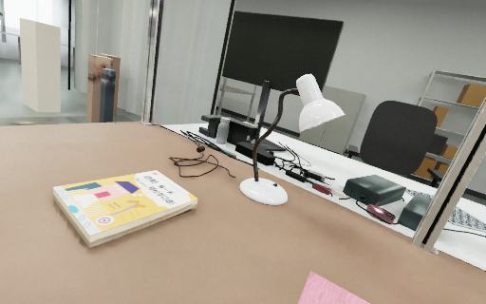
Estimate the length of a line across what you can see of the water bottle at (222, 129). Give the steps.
Actual size ≈ 12.1 cm
Opposite edges: (220, 144), (225, 117)
Size in pixels = √((225 − 220)² + (144 − 117)²) = 27 px
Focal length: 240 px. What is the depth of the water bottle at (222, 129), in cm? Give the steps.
Depth = focal length × actual size / size in pixels = 240 × 12.1 / 27 = 107.6 cm
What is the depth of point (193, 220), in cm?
52.1
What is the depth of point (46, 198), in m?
0.484
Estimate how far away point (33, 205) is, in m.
0.455
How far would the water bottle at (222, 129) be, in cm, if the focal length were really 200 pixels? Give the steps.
Depth = focal length × actual size / size in pixels = 200 × 12.1 / 27 = 89.6 cm
